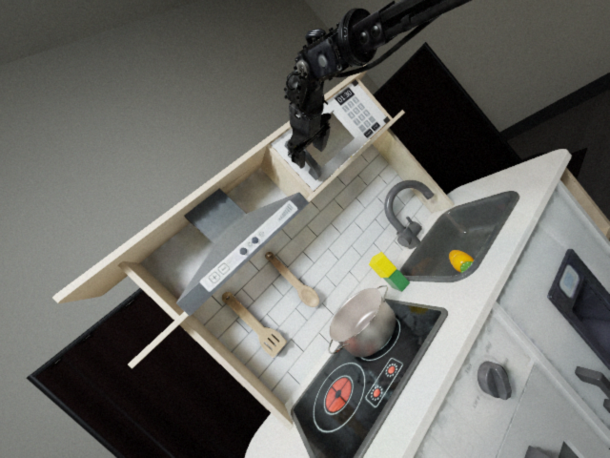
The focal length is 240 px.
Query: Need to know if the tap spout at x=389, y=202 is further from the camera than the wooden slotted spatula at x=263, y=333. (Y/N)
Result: Y.
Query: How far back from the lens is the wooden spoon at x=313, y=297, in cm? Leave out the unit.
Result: 51.2
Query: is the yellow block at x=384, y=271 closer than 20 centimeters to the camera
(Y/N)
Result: N.
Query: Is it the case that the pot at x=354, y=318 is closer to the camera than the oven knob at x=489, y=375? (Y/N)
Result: N.
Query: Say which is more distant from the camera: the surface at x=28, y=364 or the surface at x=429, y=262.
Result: surface at x=28, y=364
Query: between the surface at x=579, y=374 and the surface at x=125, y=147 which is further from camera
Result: surface at x=125, y=147
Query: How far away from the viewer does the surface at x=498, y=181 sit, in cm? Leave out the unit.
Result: 54.2
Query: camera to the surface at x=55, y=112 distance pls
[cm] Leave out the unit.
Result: 151.1
